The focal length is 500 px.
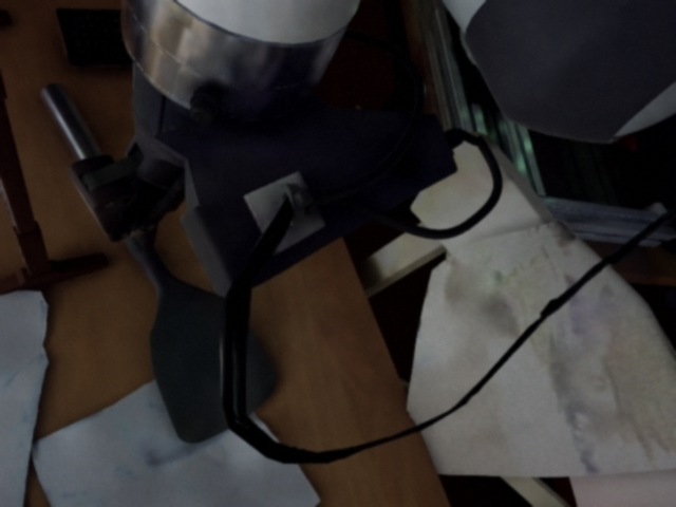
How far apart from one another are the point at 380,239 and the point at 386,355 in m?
0.997

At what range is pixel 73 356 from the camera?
39.1 cm

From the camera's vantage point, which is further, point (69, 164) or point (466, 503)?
point (466, 503)

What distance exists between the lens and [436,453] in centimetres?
47.1

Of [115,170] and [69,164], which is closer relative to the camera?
[115,170]

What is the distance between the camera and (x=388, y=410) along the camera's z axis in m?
0.474

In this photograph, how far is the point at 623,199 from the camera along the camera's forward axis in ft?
2.555

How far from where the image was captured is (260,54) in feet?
0.580

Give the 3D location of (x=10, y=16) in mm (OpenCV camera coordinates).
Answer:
(-314, -227, 482)

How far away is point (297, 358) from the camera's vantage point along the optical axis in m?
0.460

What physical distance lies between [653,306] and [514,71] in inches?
79.43

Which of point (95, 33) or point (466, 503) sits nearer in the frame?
point (95, 33)

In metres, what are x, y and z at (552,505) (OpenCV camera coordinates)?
(0.190, 0.222, 0.444)

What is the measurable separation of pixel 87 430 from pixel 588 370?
1.239ft

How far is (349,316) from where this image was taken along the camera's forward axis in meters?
0.497

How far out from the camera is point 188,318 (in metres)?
0.400

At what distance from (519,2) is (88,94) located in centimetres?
44.8

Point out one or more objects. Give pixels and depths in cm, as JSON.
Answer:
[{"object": "brown game rack", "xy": [18, 204], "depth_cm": 29.8}]
